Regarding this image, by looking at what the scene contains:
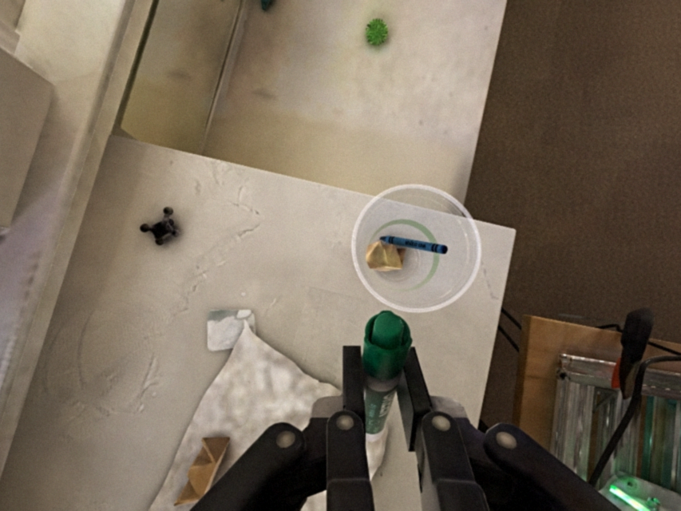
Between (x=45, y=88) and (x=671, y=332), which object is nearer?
(x=45, y=88)

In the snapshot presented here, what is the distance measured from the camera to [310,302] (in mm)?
358

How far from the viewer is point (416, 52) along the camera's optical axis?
606 millimetres

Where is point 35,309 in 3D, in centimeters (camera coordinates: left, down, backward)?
(25.7, 4.6, -29.5)

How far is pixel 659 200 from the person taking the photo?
1443mm

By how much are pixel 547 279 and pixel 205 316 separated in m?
1.459

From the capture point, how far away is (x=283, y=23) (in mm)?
614

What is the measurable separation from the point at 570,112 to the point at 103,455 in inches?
73.64

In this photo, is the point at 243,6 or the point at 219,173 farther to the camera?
the point at 243,6

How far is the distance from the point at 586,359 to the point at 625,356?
0.162 feet

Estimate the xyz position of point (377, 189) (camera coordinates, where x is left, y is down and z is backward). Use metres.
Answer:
(-0.063, -0.111, -0.584)

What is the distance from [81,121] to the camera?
30.1cm

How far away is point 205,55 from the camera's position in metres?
0.536

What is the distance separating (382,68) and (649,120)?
1.558 metres

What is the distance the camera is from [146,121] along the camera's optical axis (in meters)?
0.440

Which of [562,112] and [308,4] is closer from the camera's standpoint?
[308,4]

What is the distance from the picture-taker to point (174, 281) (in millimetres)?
362
